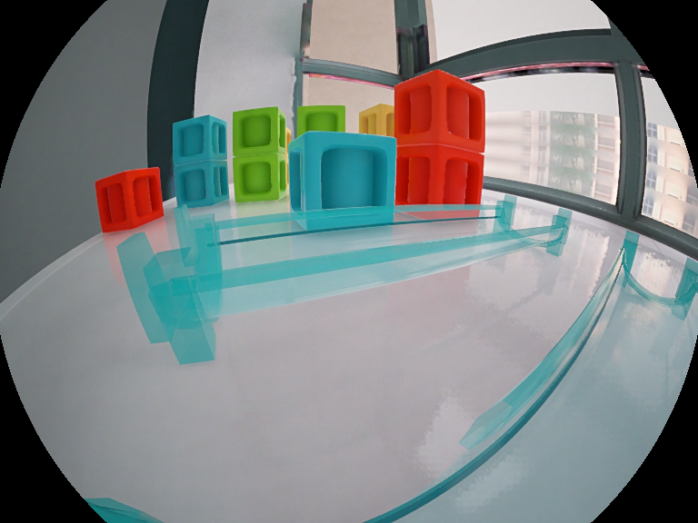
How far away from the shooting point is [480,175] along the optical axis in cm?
13.3

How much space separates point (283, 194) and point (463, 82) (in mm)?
187

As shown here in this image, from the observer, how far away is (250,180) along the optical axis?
0.682 feet

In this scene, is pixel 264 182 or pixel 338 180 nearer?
pixel 338 180

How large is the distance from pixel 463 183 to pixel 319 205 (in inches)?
3.59

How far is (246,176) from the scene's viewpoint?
0.683ft

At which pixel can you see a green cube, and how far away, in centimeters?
(264, 128), 19.2 centimeters

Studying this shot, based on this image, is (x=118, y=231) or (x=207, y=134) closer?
(x=118, y=231)

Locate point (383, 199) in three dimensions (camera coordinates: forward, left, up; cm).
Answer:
(11.4, -1.7, 3.0)

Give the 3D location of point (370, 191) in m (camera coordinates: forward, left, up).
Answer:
(0.115, -0.010, 0.034)

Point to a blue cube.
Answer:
(210, 133)

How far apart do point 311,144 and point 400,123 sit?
81mm

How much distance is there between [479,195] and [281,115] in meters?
0.187

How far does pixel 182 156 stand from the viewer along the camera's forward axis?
0.185 metres

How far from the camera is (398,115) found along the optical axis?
137 millimetres

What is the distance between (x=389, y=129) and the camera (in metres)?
0.198

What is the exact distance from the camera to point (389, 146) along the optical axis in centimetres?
10.4

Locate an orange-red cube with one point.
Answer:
(126,199)

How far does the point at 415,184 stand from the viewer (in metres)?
0.141

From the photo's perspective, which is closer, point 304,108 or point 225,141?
point 304,108
